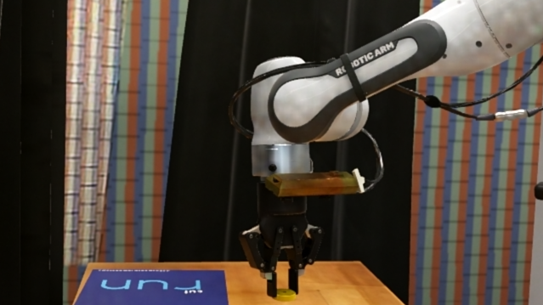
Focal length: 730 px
In terms of depth, which comes first from the camera: the surface at [233, 179] or the surface at [325, 175]? Tell me briefly.
The surface at [325, 175].
depth of the surface at [190, 74] relative to the surface at [201, 287], how much more
Measure in centimetres. Tell me briefly.
It's 62 cm deeper.
Give me the depth of the surface at [215, 104]. Measure in centimetres. Tell me briefly.
164 cm or so.
How far does the surface at [342, 9] lie from the point of view of this shot, in centimetres? Tell me briefly.
I'd say 167 cm.
So how far away from us is the surface at [193, 172] in this picture, in centimetres? Tell me briefly.
The camera is 164 cm from the surface at [193, 172].
Please determine how far apart the surface at [193, 172] and the surface at [325, 175] are. Measure in centimetres. Tell me briefly.
Around 64 cm.
How far is the surface at [215, 104] located from the surface at [190, 74], in centimetres? Tell me briefly.
Close to 9 cm.
